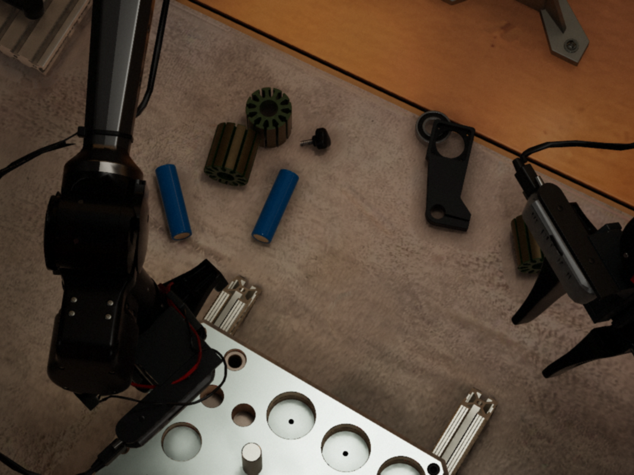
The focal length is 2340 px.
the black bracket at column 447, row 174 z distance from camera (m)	2.0
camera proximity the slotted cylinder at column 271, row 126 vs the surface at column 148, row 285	surface at column 148, row 285
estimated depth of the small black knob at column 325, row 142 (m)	2.0
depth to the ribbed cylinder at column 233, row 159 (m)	2.0
